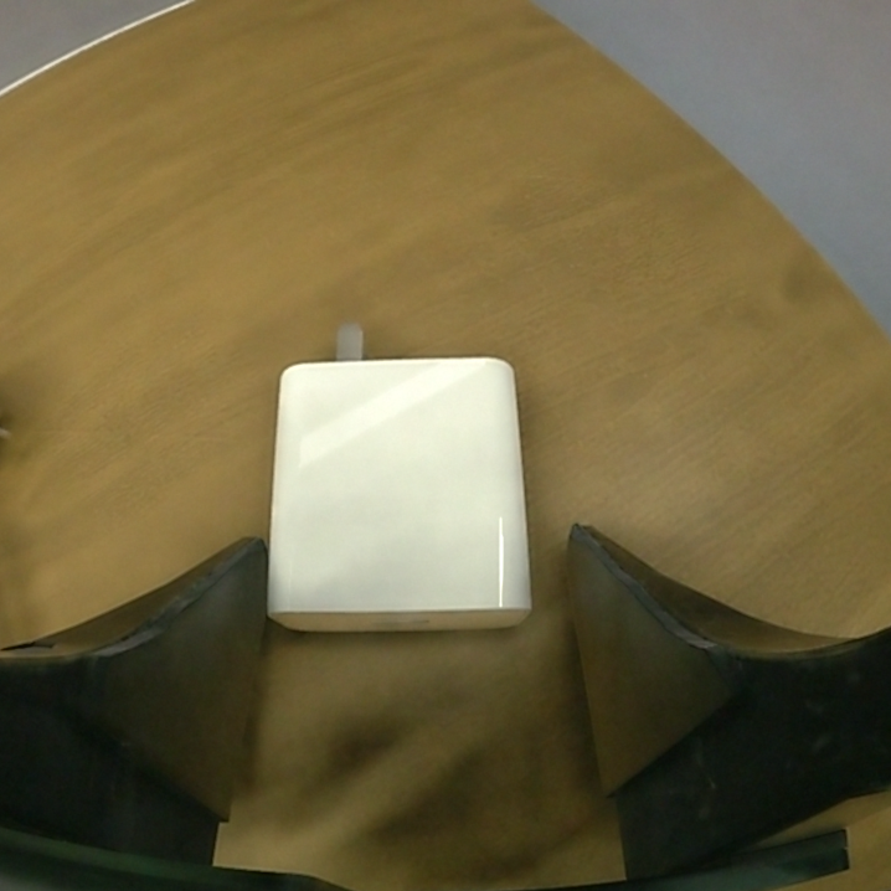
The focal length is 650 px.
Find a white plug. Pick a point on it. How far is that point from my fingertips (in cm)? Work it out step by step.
Where the fingertips would meet: pixel (411, 524), depth ~ 14.5 cm
White plug: pixel (412, 519), depth ~ 13.1 cm
Ahead = object depth - fingertip depth = 13.1 - 14.5 = -1.4 cm
Right of the fingertips ~ 0.0 cm
Down from the fingertips ~ -0.2 cm
Straight-line distance = sqrt(ahead**2 + right**2 + down**2) = sqrt((-1.4)**2 + 0.0**2 + (-0.2)**2) = 1.4 cm
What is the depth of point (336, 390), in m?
0.142
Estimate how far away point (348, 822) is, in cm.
13.9
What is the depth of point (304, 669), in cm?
15.2
